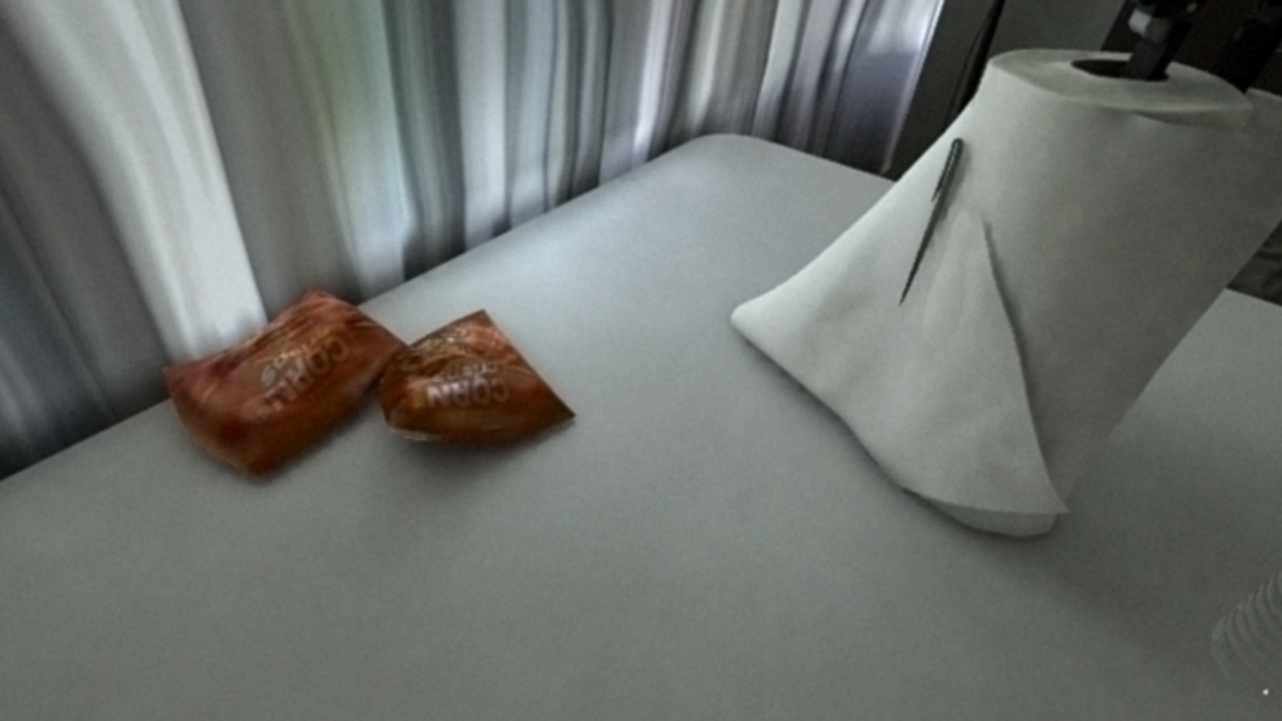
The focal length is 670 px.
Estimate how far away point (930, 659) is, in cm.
39.2
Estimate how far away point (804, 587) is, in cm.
42.6
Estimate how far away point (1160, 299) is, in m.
0.35
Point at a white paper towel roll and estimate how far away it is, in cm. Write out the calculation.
Location: (969, 366)
Opposite edges: (869, 454), (1151, 81)
Span in the image = √((1151 - 869)² + (454 - 81)²) = 468 px
Actual span ≈ 28.1 cm
Distance from the camera = focal length · actual span / span in the image = 670 · 28.1 / 468 = 40.2 cm
